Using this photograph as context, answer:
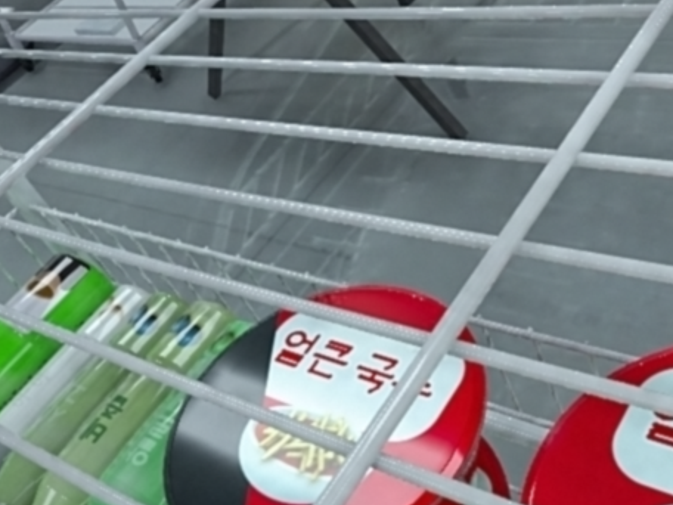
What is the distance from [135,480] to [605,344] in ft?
2.065

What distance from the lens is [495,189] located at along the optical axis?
3.895 ft

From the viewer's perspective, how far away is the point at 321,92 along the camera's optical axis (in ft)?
5.171

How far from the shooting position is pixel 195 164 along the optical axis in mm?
1562

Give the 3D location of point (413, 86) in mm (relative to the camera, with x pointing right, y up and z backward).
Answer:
(115, 242, -1261)

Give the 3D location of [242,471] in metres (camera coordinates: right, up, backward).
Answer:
(-0.034, -0.081, -0.316)

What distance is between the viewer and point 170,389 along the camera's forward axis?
0.505 meters

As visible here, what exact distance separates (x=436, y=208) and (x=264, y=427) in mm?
905

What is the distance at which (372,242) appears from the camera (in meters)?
1.208

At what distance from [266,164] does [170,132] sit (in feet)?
1.018

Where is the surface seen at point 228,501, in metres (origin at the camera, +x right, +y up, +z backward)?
(-0.039, -0.090, -0.308)

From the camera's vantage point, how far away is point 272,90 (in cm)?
165.2

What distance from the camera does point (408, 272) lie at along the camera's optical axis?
1135mm

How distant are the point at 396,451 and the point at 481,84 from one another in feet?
3.827

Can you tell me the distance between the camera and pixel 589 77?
17.8 cm

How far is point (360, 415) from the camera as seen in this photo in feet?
1.027
